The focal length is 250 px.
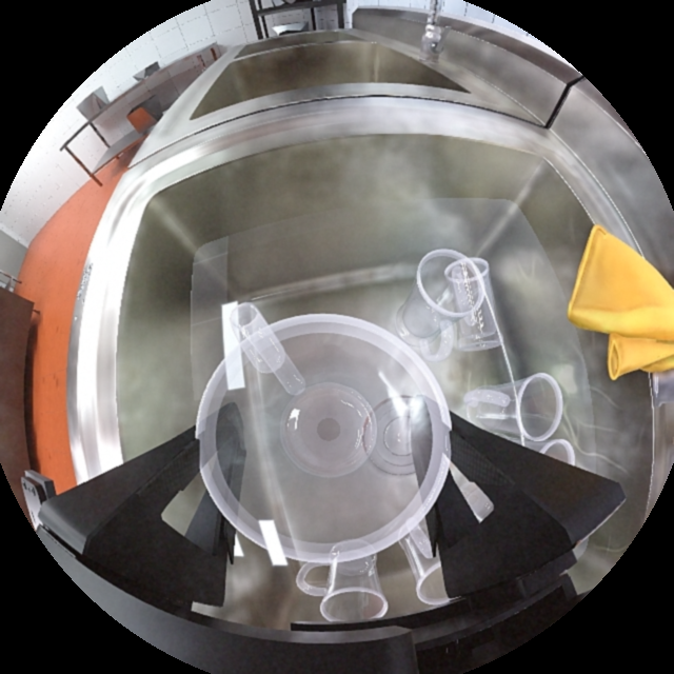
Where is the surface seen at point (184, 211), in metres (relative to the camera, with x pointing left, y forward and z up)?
(0.146, 0.186, 0.121)

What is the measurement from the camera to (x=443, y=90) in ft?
0.64

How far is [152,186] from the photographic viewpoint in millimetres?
155

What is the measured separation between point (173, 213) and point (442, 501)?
0.28 meters

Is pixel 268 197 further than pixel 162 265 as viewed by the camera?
Yes

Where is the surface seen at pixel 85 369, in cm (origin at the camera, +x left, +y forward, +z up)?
(17.4, 10.7, -2.2)

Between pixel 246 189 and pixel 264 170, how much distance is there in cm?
2.6

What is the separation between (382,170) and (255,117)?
137mm

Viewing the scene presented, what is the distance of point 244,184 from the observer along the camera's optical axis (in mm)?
181

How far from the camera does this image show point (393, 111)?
158 millimetres

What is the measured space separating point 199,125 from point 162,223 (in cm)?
12.7

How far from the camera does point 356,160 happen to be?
18.0cm

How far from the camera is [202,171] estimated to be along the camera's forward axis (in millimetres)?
152

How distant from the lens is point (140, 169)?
15.9 centimetres

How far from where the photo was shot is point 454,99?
172mm

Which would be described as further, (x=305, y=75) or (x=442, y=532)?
(x=305, y=75)

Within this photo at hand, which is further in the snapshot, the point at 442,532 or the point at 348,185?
the point at 348,185
